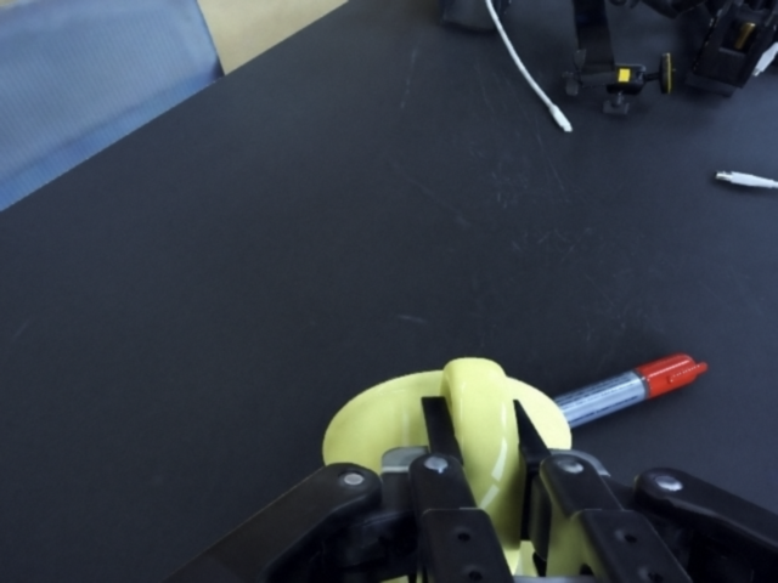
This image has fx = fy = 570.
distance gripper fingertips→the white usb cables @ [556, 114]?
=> Approx. 0.42 metres.
